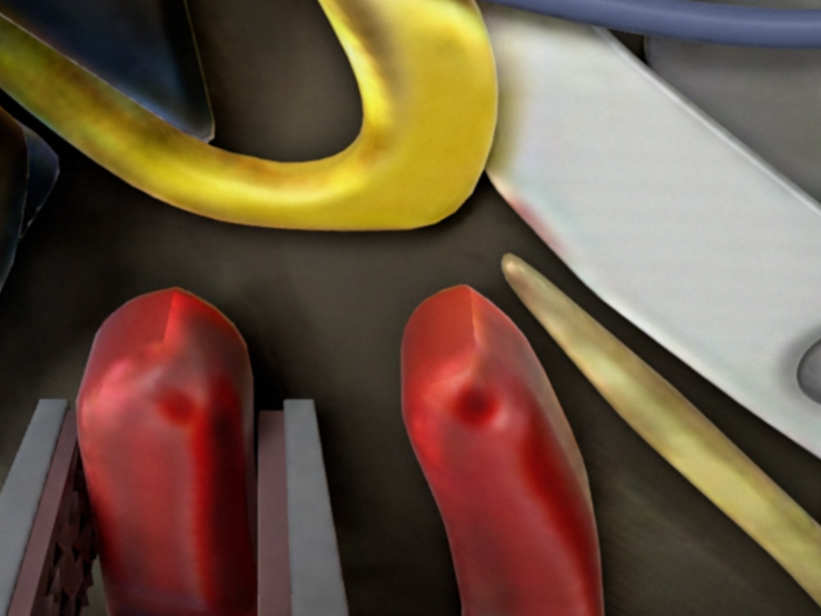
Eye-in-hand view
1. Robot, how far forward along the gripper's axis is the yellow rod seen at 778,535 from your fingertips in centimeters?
That'd be 0.7 cm.
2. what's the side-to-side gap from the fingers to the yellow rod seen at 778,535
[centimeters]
Something like 8.1 cm to the right.
